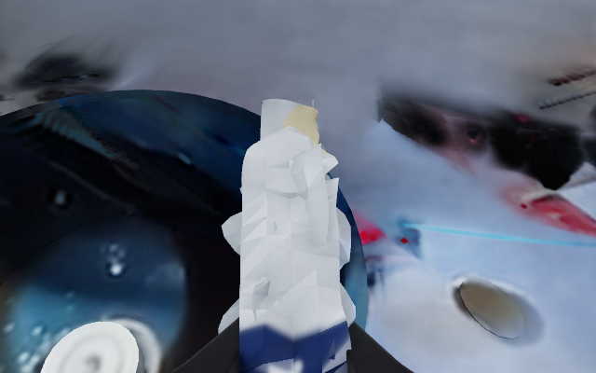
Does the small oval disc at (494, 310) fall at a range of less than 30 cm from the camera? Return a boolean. True
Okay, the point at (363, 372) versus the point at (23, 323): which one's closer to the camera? The point at (363, 372)
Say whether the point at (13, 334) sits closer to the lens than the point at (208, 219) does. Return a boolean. True
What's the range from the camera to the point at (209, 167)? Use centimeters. 25.6 cm
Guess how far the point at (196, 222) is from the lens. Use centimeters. 26.4 cm
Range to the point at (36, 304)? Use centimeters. 22.8 cm
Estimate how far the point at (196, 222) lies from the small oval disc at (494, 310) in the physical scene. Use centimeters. 17.4 cm
